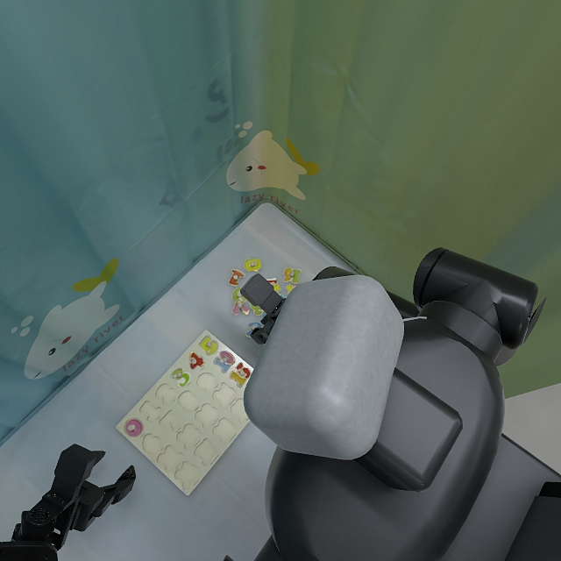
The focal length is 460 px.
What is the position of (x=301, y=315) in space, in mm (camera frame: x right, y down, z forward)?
(18, 31, 411)

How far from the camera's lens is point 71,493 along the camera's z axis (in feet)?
2.360

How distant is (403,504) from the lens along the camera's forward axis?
43.8 centimetres

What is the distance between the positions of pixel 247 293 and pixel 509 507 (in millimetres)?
522

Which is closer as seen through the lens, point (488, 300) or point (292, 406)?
point (292, 406)

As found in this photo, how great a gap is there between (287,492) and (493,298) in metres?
0.320

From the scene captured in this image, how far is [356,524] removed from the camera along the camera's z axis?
0.430 metres

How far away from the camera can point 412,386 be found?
39.9 cm

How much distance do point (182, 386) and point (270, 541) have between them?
630mm

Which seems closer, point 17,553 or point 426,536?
point 426,536

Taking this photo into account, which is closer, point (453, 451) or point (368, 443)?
point (368, 443)

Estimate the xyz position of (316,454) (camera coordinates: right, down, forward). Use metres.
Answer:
(0.029, 0.144, 0.383)

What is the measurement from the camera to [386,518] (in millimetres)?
433

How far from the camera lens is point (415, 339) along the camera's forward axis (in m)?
0.502

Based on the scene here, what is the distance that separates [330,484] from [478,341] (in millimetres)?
229

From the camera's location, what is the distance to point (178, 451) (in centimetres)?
100.8

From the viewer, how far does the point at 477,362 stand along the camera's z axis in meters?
0.494
